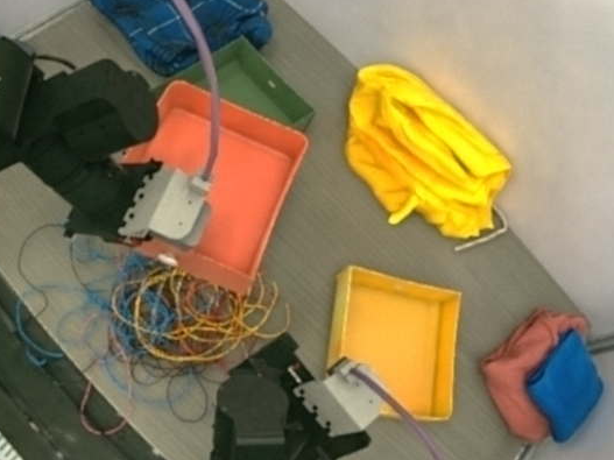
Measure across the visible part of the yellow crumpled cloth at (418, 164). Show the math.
Physical span: about 20.0 cm
Edges: (382, 204), (463, 117)
Span in the image = sqrt((463 - 382)^2 + (204 - 117)^2) = 119 px
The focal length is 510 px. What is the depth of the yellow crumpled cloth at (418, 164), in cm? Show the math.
Distance from the camera = focal length * physical span / span in the image = 510 * 20.0 / 119 = 85.7 cm
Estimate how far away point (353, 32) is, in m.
0.859
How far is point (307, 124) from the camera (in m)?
0.803
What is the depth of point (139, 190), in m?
0.411
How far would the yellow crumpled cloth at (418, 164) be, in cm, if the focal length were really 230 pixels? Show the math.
Distance from the camera = focal length * physical span / span in the image = 230 * 20.0 / 119 = 38.7 cm
